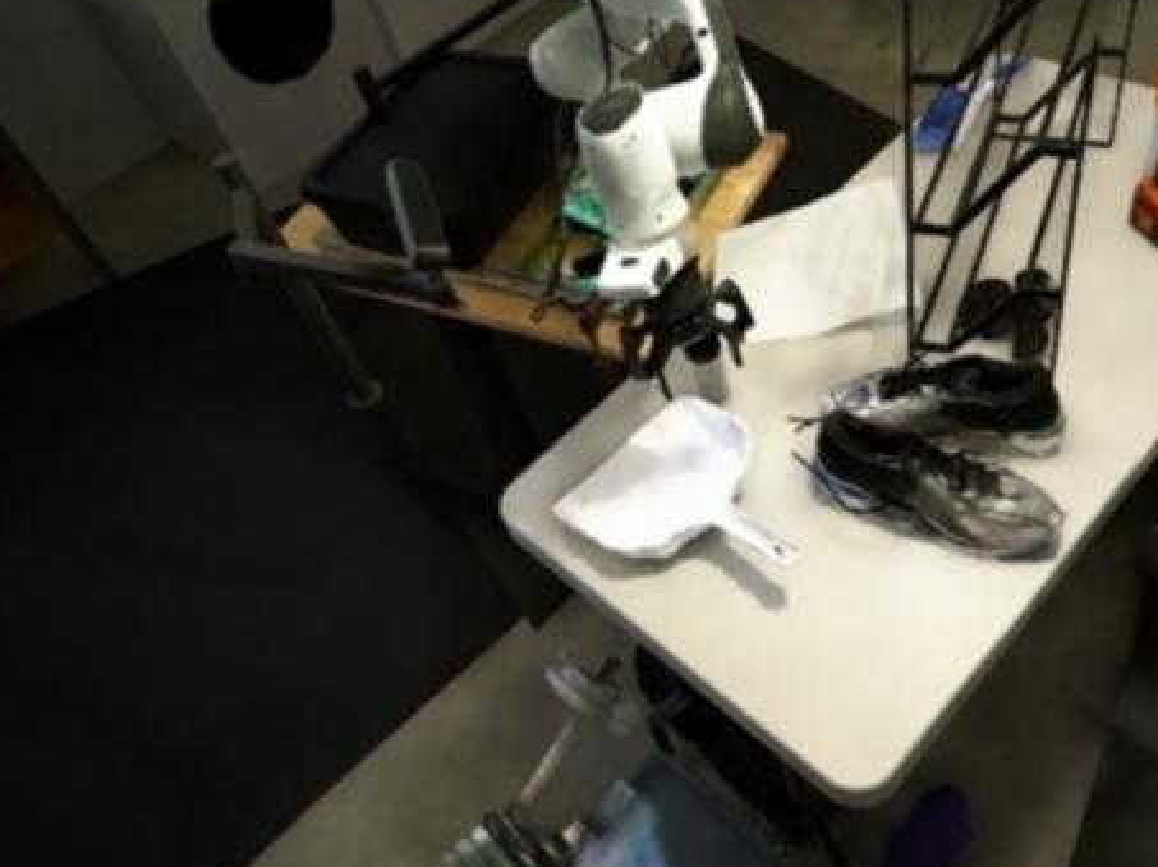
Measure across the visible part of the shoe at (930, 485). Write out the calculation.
Real span ≈ 27.8 cm
Opposite edges: (815, 444), (1057, 532)
Apparent span = √((1057 - 815)² + (532 - 444)²) = 258 px
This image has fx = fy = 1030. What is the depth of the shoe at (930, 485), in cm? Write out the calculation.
Distance = focal length × real span / apparent span = 1030 × 27.8 / 258 = 111.0 cm
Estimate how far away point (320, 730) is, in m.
2.181
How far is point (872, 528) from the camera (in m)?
1.218
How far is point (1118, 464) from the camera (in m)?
1.206
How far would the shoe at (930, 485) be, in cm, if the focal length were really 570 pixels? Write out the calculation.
Distance = focal length × real span / apparent span = 570 × 27.8 / 258 = 61.4 cm
